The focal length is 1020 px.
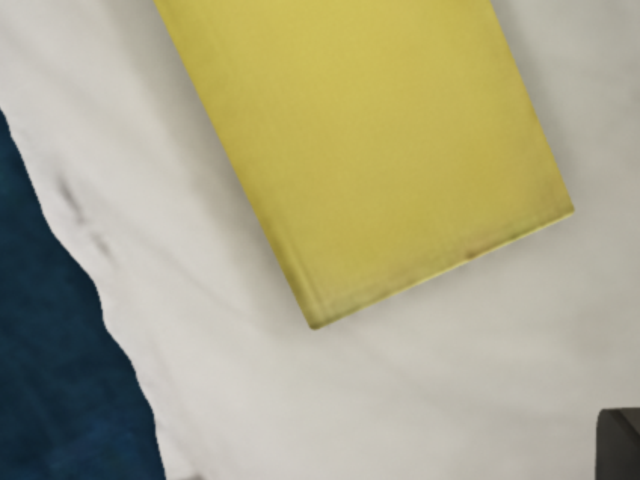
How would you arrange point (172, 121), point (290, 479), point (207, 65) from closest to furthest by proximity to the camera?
point (207, 65) < point (172, 121) < point (290, 479)

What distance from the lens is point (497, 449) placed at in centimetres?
28.4

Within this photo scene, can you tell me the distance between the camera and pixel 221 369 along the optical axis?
0.276m

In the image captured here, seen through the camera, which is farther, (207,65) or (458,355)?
(458,355)

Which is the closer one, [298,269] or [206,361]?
[298,269]

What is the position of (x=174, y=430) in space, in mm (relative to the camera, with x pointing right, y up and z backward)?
(-39, -52, -279)

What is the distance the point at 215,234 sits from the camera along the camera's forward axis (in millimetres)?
268

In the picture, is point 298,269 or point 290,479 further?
point 290,479

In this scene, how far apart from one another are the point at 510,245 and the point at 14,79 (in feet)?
0.443

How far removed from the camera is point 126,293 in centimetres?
27.0

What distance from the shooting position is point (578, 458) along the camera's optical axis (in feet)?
0.935

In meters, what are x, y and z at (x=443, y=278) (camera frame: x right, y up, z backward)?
(0.033, -0.010, -0.273)

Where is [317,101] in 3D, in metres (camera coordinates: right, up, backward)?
(-0.001, 0.032, -0.236)

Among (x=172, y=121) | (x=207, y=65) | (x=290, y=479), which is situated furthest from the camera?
(x=290, y=479)

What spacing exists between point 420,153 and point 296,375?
0.243 feet

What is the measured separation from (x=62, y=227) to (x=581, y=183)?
13.6 cm

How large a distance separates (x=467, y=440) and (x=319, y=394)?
1.69 inches

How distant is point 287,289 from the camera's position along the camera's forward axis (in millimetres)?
272

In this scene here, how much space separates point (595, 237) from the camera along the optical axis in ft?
0.894

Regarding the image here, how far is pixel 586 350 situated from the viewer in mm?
278

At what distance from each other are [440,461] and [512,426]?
0.87 inches

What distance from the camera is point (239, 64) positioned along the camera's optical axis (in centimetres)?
23.4

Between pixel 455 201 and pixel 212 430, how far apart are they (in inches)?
3.71
